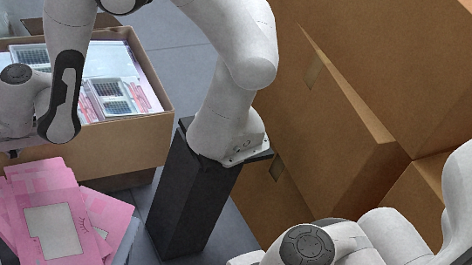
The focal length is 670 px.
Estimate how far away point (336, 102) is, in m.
1.653
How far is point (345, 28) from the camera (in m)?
1.608
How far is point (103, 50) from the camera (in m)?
2.036
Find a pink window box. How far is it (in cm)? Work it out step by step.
Pixel: (70, 242)
Opposite edges: (12, 230), (86, 212)
Apparent span = √((86 - 12)² + (230 - 212)²) = 76 px
True span ≈ 18.6 cm
Distance from the camera = focal length · true span / apparent span = 670 · 18.6 / 76 = 164.0 cm
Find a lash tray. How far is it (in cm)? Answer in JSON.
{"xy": [112, 101], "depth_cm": 191.1}
